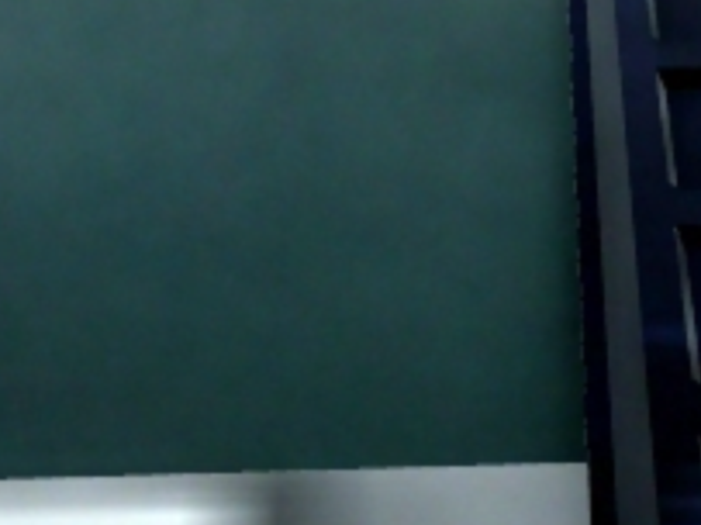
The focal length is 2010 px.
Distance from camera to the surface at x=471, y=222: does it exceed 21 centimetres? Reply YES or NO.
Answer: YES
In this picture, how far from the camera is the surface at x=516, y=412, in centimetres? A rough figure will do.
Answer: 34 centimetres
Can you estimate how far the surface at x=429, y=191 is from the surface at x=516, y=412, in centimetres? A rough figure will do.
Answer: 8 centimetres
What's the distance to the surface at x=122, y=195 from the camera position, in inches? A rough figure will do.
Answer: 16 inches
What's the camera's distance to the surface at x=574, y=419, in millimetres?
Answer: 333 millimetres
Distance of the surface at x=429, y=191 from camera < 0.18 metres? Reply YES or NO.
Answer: NO
